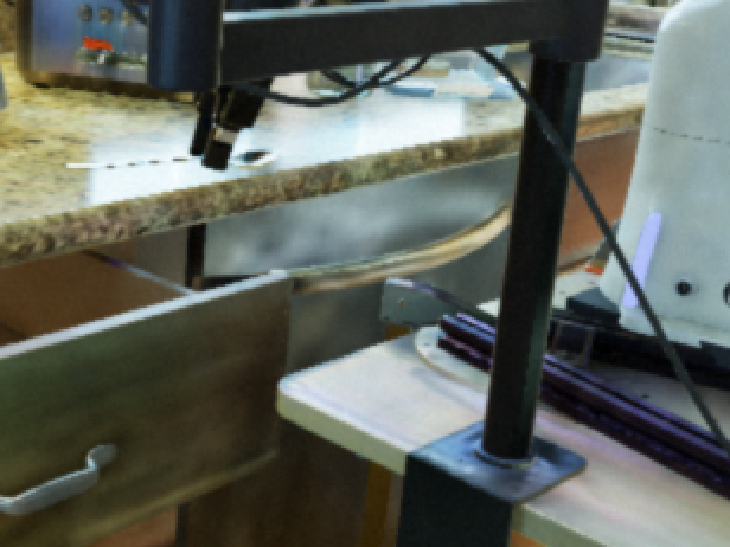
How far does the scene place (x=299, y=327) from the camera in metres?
1.206

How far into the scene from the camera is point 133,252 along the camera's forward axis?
0.991 meters

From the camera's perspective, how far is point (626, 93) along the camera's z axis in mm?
1655

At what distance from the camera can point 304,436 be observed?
1267 millimetres

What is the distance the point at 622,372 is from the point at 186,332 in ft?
1.042

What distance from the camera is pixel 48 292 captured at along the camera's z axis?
3.403 ft

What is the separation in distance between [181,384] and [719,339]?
1.247 ft

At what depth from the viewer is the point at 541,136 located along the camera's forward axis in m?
0.664

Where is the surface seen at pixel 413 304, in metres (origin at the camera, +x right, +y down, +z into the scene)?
(0.037, 0.024, 0.926)

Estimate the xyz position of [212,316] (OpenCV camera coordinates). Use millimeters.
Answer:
(-108, 30, 833)

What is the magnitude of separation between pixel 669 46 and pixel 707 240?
143 mm

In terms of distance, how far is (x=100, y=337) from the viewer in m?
0.756

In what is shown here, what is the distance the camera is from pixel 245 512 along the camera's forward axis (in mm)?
1211

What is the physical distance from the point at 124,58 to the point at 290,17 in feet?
2.838

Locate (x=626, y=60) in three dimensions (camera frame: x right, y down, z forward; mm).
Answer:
(496, -407, 2320)

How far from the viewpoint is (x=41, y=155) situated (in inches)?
40.16
